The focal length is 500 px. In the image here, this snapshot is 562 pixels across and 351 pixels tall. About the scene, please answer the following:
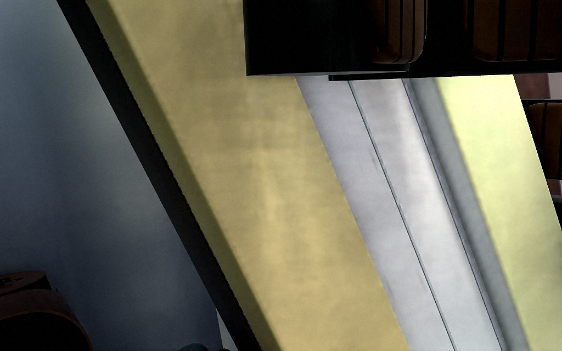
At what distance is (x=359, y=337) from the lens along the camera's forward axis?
9.1cm

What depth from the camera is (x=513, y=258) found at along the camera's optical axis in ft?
0.373

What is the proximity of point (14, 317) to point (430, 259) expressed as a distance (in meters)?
0.588

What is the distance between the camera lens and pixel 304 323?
0.085 metres

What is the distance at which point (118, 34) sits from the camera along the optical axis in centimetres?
7.2

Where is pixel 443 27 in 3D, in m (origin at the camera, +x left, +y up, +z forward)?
(-0.021, 0.019, 0.066)

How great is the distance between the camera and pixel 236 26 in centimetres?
7.9

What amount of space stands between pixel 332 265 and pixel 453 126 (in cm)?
4.0

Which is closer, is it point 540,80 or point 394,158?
point 394,158

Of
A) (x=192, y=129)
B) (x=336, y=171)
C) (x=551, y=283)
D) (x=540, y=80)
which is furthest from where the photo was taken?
(x=540, y=80)

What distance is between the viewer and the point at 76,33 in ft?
0.294

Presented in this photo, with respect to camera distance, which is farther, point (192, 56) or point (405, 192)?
point (405, 192)

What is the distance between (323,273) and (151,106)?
40 mm

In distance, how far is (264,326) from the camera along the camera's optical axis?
0.084 meters

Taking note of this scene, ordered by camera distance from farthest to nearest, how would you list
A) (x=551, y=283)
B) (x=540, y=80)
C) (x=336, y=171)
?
1. (x=540, y=80)
2. (x=551, y=283)
3. (x=336, y=171)

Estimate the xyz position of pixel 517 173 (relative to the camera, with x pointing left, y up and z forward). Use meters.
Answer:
(-0.054, 0.000, 0.114)

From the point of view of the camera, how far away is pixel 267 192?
82 millimetres

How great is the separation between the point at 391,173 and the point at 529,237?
0.040m

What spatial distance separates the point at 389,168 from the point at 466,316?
4.1cm

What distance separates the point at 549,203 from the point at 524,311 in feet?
0.086

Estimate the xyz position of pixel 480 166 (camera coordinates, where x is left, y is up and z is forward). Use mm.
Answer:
(-43, 2, 108)

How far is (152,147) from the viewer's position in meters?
0.086

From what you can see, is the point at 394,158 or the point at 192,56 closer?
the point at 192,56
